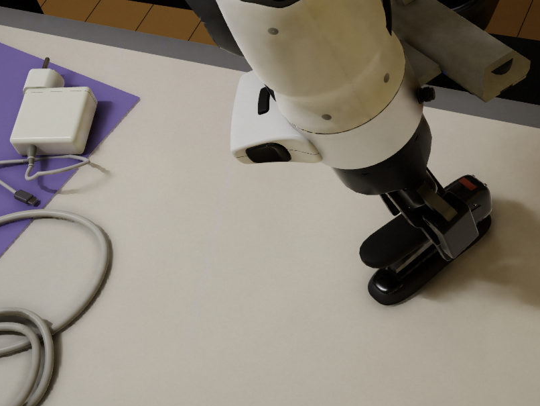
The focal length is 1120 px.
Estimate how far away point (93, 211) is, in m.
1.035
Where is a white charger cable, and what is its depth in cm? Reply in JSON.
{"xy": [24, 195], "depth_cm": 105.3}
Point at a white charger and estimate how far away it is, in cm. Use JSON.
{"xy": [51, 109], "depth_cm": 108.4}
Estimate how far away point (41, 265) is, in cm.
100.7
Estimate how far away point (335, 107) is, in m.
0.682
